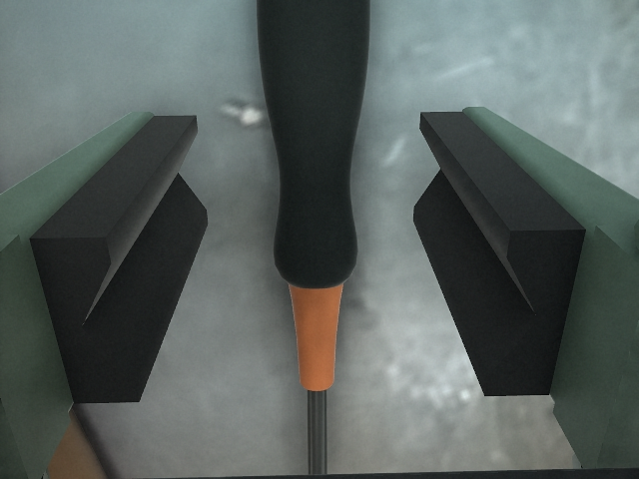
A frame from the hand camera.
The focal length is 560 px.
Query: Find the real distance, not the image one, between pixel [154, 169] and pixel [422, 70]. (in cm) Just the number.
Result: 8.3
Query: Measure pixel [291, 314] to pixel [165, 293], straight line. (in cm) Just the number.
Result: 6.4
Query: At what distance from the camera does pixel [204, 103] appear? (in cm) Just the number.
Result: 13.4
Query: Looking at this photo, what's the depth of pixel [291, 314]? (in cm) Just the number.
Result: 14.0
